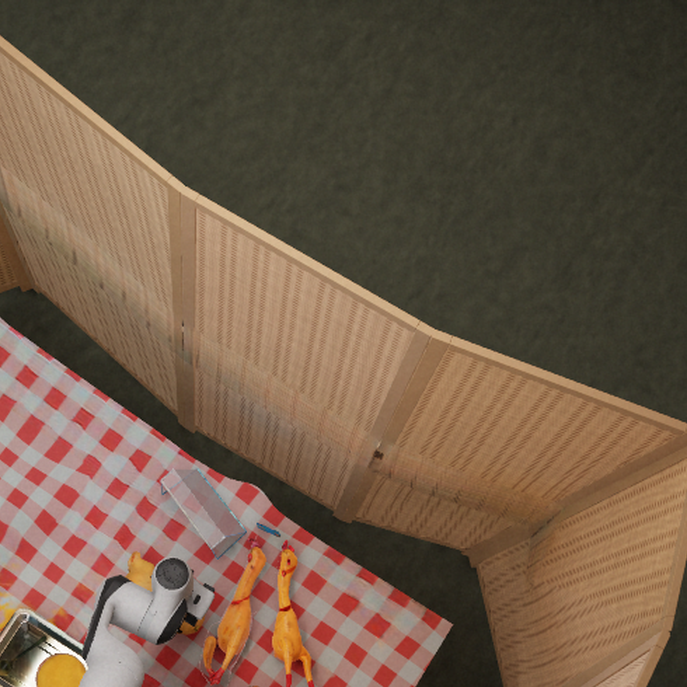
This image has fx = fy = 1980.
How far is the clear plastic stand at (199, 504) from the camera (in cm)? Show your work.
Physical size ≈ 23.2 cm
Endpoints: (171, 471), (234, 545)
Size in the image = √((234 − 171)² + (545 − 471)²) = 97 px
Depth = focal length × physical size / size in the image = 1980 × 23.2 / 97 = 473.6 cm
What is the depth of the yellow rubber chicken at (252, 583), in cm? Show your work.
Physical size ≈ 38.2 cm
Endpoints: (209, 682), (276, 530)
Size in the image = √((276 − 209)² + (682 − 530)²) = 166 px
Depth = focal length × physical size / size in the image = 1980 × 38.2 / 166 = 455.6 cm
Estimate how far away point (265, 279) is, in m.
3.884
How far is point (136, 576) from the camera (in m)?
4.410
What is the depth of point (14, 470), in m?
4.585
